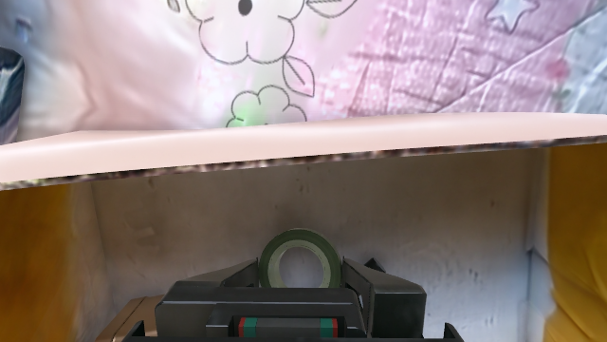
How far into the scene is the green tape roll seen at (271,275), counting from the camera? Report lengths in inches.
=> ~7.1 inches
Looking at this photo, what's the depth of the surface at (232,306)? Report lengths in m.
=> ~0.099 metres
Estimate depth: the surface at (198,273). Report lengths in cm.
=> ~21.4 centimetres
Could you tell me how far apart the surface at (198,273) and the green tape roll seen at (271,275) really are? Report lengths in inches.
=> ~2.5 inches
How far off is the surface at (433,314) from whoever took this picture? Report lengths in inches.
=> ~8.7 inches
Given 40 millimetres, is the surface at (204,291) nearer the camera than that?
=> No
